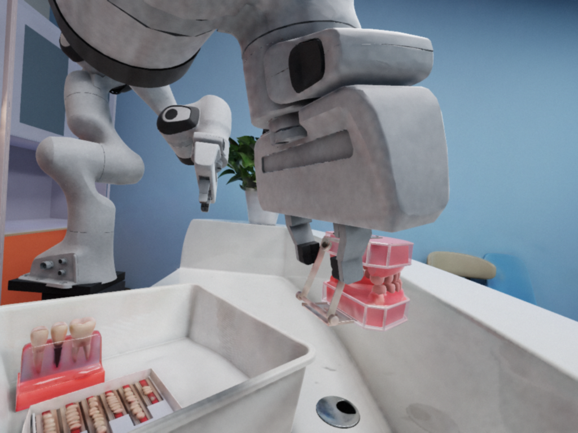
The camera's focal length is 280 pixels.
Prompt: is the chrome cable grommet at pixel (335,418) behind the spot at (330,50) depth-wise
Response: yep

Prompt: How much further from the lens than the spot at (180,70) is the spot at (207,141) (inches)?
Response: about 15.5 in

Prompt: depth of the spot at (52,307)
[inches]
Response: about 16.3 in

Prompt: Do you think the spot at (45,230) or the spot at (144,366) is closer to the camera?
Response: the spot at (144,366)

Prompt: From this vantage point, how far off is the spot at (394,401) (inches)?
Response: about 14.6 in

